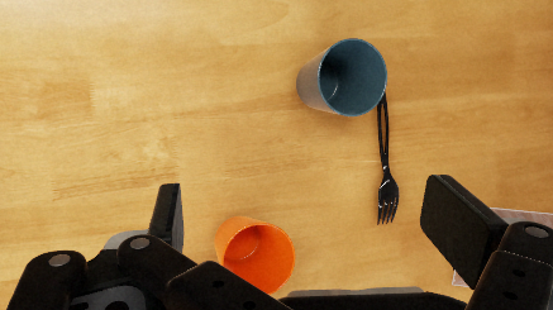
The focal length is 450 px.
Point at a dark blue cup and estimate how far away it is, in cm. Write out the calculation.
Location: (358, 76)
Endpoints: (308, 106), (382, 57)
Size in pixels = sqrt((382 - 308)^2 + (106 - 57)^2) = 89 px
True size ≈ 9.0 cm
Depth = focal length * true size / size in pixels = 450 * 9.0 / 89 = 45.5 cm
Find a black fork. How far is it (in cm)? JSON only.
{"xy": [391, 191], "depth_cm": 54.5}
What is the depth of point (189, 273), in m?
0.094
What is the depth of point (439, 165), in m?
0.575
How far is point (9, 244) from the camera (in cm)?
46.8
